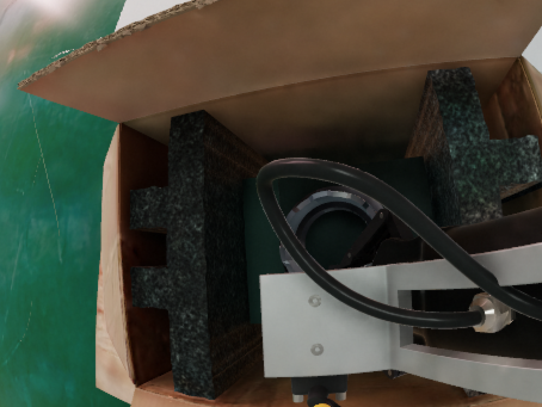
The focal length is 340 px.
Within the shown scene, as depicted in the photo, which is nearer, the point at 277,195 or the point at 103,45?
the point at 103,45

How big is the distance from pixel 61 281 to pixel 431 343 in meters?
1.61

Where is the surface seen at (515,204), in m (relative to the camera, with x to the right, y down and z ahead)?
(0.254, 0.007, 0.286)

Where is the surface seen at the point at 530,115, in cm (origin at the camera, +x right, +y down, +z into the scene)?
(22.5, -7.0, 22.2)

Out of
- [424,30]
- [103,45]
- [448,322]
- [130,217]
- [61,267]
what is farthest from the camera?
[61,267]

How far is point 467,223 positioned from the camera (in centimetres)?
23.0

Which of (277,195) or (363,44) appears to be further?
(277,195)

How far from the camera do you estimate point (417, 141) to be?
384 mm

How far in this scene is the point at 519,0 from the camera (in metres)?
0.14

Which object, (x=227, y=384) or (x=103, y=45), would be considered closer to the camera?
(x=103, y=45)

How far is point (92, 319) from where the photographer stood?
4.066 feet

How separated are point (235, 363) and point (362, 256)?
182mm

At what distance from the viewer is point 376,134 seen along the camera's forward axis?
411mm

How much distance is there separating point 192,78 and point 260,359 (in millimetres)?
334

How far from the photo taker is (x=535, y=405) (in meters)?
0.17

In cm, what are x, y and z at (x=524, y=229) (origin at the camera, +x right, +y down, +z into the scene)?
(9.5, 1.2, 10.2)

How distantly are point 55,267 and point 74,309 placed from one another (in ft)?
0.76

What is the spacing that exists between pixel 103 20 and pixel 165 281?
5.954 feet

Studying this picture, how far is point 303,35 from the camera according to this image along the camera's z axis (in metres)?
0.19

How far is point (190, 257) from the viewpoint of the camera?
0.30m

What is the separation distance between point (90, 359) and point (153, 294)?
129.2cm

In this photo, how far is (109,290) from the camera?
367mm

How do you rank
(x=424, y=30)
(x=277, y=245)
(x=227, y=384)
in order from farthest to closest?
(x=277, y=245) → (x=227, y=384) → (x=424, y=30)
